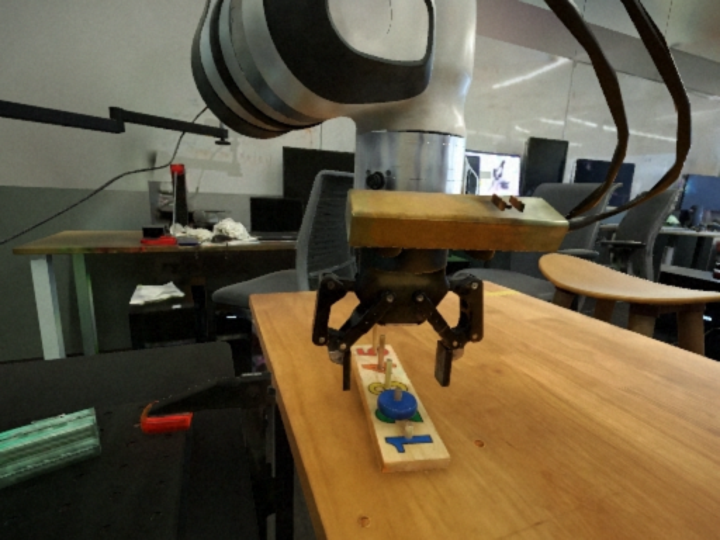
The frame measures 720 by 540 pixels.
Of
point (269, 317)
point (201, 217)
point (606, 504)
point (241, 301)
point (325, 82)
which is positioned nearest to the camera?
point (325, 82)

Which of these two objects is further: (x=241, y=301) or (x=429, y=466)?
(x=241, y=301)

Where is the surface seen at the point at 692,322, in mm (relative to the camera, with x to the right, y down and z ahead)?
(705, 112, 770)

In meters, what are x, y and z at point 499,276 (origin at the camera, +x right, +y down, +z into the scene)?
(0.756, 0.034, 1.961)

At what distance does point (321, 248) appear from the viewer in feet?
4.795

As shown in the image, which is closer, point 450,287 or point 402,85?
point 402,85

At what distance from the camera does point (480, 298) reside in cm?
31.7

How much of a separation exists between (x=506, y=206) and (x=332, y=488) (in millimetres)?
232

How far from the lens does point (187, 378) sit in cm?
40.2

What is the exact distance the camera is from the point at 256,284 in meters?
1.693

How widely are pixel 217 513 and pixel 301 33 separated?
0.290 m

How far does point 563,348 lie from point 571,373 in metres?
0.086

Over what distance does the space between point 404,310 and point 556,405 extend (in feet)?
0.706

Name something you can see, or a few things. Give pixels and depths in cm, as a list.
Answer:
- blue disk [397, 409]: 32.6 cm
- wooden peg rack [401, 438]: 30.5 cm
- stool [556, 269]: 91.7 cm

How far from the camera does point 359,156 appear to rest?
278 millimetres

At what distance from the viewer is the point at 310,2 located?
175 millimetres

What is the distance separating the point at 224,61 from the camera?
23.2cm

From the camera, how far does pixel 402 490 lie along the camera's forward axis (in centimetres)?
26.7
